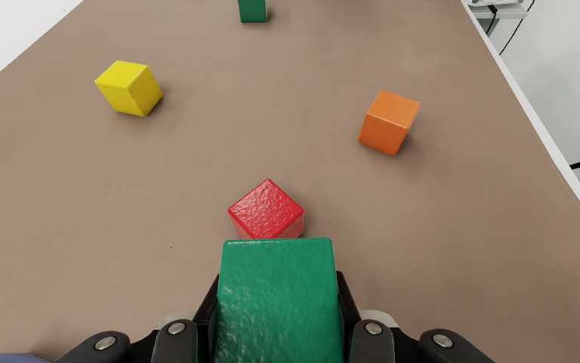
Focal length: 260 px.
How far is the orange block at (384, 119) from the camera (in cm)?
28.3
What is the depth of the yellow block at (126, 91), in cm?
35.3
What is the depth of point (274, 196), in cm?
23.4
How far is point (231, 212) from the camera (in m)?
0.23
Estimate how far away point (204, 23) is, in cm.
50.1
